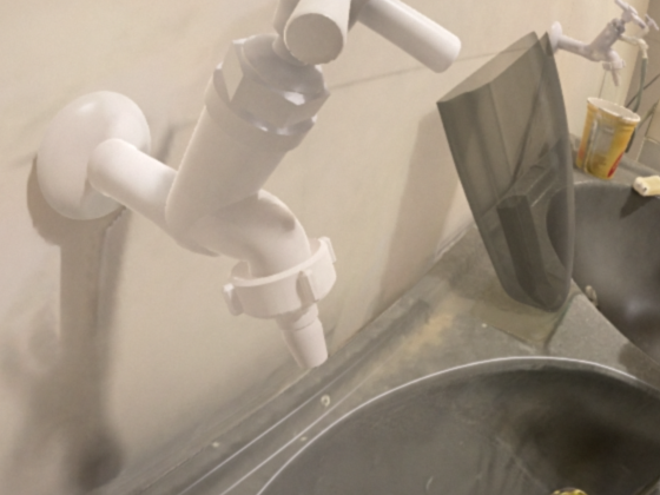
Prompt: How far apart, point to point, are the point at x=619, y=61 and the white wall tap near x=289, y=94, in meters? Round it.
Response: Roughly 0.61 meters

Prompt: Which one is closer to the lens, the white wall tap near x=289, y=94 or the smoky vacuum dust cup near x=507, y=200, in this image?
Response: The white wall tap

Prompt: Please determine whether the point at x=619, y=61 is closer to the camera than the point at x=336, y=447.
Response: No

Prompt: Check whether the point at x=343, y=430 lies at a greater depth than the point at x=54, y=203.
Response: Yes

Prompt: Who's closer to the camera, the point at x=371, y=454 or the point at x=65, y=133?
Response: The point at x=65, y=133

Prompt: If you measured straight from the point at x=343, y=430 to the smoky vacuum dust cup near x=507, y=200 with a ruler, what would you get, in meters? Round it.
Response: Roughly 0.22 meters

